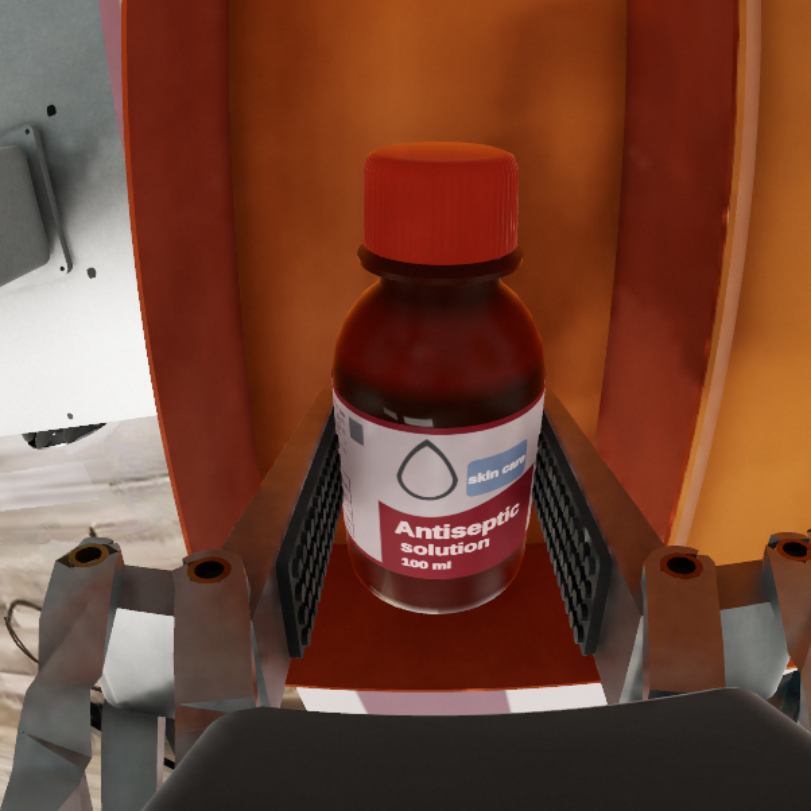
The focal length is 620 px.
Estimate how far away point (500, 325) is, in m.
0.117
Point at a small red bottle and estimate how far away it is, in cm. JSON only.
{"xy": [404, 419], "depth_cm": 11.5}
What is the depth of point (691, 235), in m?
0.127
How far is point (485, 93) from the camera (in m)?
0.167
